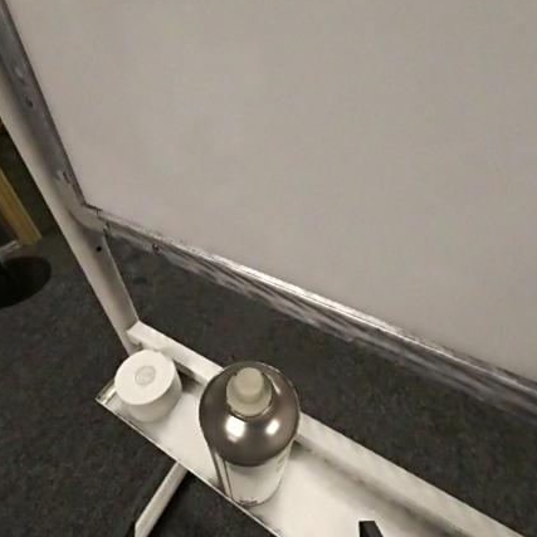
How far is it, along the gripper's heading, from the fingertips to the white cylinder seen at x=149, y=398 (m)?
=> Around 0.168 m.
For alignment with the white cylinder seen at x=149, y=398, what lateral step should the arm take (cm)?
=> Left by 9.6 cm.
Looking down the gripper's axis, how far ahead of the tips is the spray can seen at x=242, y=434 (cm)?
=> Around 4.1 cm.
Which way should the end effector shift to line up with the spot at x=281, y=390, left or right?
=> Right.
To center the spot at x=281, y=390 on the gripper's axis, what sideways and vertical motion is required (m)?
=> Right by 0.023 m and up by 0.036 m.
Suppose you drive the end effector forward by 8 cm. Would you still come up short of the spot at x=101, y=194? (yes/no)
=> No.
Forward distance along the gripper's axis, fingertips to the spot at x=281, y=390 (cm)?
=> Around 5.9 cm.
